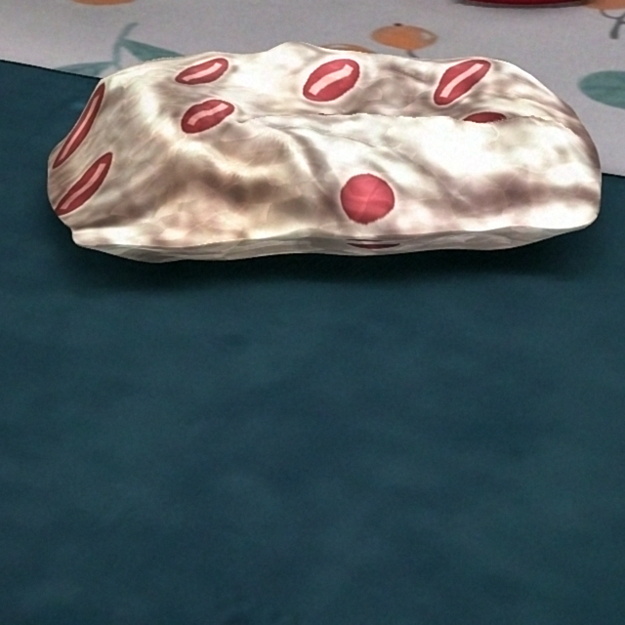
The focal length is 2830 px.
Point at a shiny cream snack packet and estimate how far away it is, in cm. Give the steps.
Pixel: (460, 126)
Opposite edges: (49, 158), (592, 138)
Size in pixels = sqrt((592 - 49)^2 + (158 - 138)^2) = 543 px
Physical size ≈ 15.5 cm
Depth = focal length * physical size / size in pixels = 2830 * 15.5 / 543 = 80.8 cm
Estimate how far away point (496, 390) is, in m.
0.72
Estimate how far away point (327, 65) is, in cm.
82.6
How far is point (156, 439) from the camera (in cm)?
69.5
